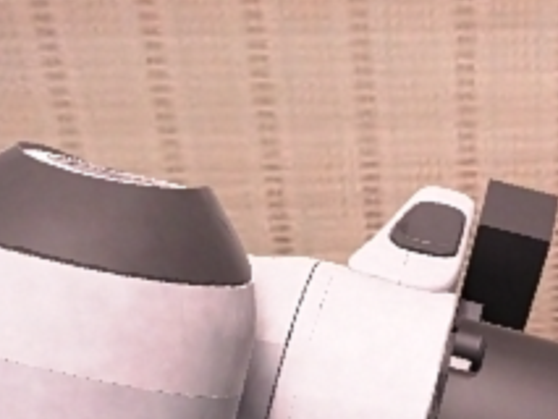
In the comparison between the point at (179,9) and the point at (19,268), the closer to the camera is the point at (19,268).
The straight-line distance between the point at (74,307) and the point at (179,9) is 0.587 m.
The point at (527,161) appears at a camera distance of 0.963 m.
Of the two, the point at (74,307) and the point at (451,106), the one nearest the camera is the point at (74,307).
